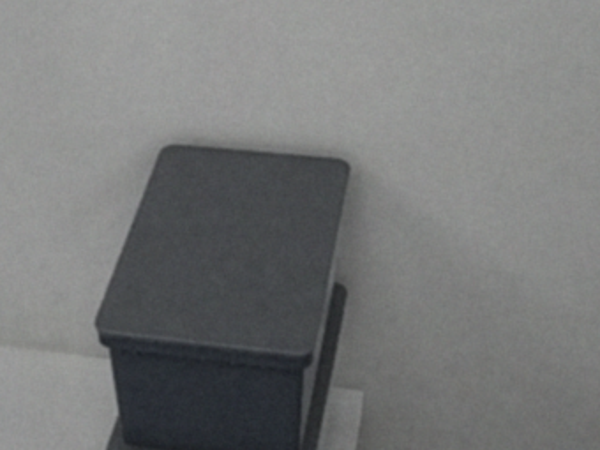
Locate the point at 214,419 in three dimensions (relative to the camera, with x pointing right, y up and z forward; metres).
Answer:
(-0.064, -0.145, 1.083)

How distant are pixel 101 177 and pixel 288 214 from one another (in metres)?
0.21

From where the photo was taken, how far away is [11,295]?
1.37 m

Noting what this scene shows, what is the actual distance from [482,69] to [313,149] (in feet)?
0.52

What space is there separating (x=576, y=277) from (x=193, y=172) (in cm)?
33.7

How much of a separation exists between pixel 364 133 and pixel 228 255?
171 mm

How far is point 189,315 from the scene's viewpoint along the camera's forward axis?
3.431ft

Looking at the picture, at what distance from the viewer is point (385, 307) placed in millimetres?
1302

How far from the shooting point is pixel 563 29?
1.10 metres

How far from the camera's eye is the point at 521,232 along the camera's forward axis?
122.6 cm

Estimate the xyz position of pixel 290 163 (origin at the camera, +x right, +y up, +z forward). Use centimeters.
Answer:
(-0.8, 5.1, 119.4)

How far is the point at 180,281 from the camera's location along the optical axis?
1.07 metres

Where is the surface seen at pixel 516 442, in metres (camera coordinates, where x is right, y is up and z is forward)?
(0.200, -0.201, 1.377)

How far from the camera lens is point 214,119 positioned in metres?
1.20

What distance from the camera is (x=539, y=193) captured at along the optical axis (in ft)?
3.94

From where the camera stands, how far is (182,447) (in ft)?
3.64
